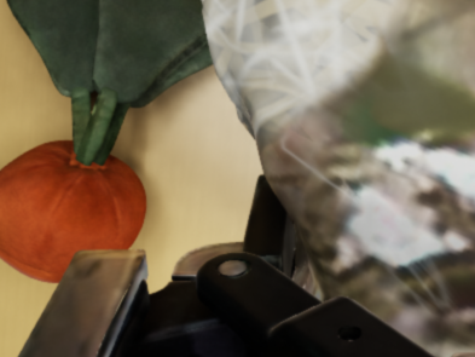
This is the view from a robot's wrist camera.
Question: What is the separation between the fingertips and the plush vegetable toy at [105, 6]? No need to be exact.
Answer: Approximately 29 centimeters.

